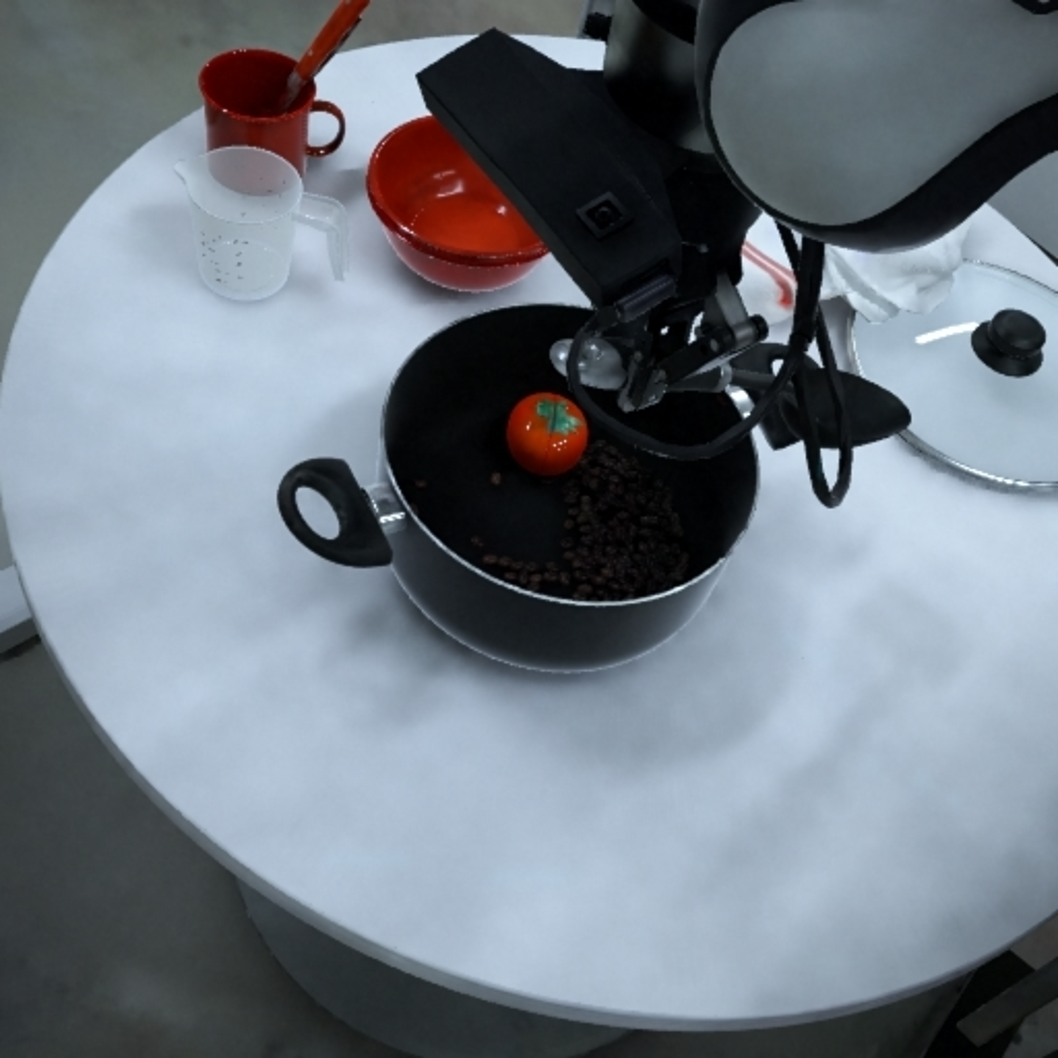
> How wide is the red tomato where the fingers would close on it? In metres, please. Digits only.
0.056
> From where this photo was taken, how far away is the red tomato? In metres, please. Digits only.
0.949
